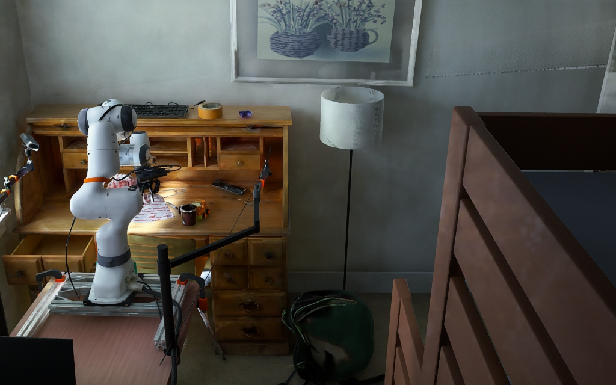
Question: Give me the depth of the desk drawer seen at [257, 309].
A: 5.9 m
B: 3.2 m
C: 11.0 m
Answer: B

Question: Find the depth of the black keyboard seen at [142, 109].
A: 3.1 m
B: 1.9 m
Answer: A

Question: Compute the norm of the vector from the desk drawer seen at [257, 309] to the dark green bag seen at [323, 323].
A: 0.6 m
B: 0.4 m
C: 0.2 m
D: 0.1 m
Answer: B

Question: Looking at this photo, what's the depth of the spot at [187, 271]?
A: 4.3 m
B: 3.0 m
Answer: B

Question: Straight-line distance, the black keyboard seen at [142, 109] to the spot at [163, 274]?
A: 0.8 m
B: 1.3 m
C: 3.7 m
D: 2.2 m
Answer: B

